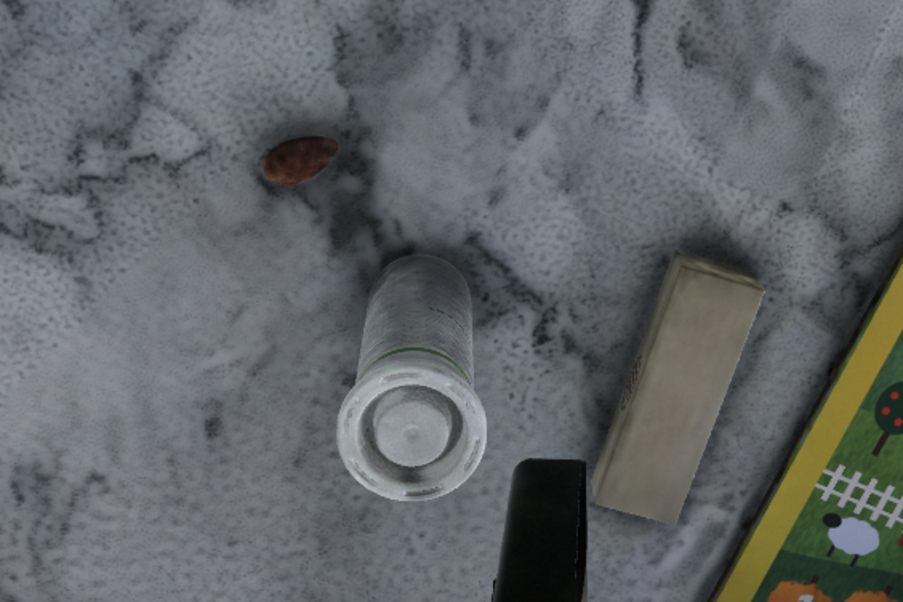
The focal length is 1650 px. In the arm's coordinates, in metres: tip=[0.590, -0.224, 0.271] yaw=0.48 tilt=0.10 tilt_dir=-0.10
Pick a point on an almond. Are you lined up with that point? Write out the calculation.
Almond: at (314, 152)
Spot straight below the gripper: (624, 5)
Error right in the picture ~ -0.081 m
Error up in the picture ~ -0.039 m
Picture right, in the arm's axes = (cos(yaw), sin(yaw)) = (cos(0.48), sin(0.48)) = (0.887, 0.462)
Picture up, in the arm's axes = (-sin(yaw), cos(yaw)) = (-0.462, 0.887)
Move = error right * picture right + error up * picture up = -0.081 * (0.887, 0.462) + (-0.039) * (-0.462, 0.887) = (-0.054, -0.072) m
New position = tip + move = (0.590, -0.224) + (-0.054, -0.072) = (0.536, -0.296) m
Distance to move = sqrt((-0.054)**2 + (-0.072)**2) = 0.090 m
Lined up (within 0.02 m)? 0.090 >= 0.02, so no
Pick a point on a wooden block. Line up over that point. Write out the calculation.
Wooden block: at (700, 290)
Spot straight below the gripper: (624, 5)
Error right in the picture ~ 0.022 m
Error up in the picture ~ -0.075 m
Picture right, in the arm's axes = (cos(yaw), sin(yaw)) = (cos(0.48), sin(0.48)) = (0.887, 0.462)
Picture up, in the arm's axes = (-sin(yaw), cos(yaw)) = (-0.462, 0.887)
Move = error right * picture right + error up * picture up = 0.022 * (0.887, 0.462) + (-0.075) * (-0.462, 0.887) = (0.054, -0.056) m
New position = tip + move = (0.590, -0.224) + (0.054, -0.056) = (0.644, -0.280) m
Distance to move = sqrt(0.054**2 + (-0.056)**2) = 0.078 m
Lined up to begin with (within 0.02 m)? 0.078 >= 0.02, so no
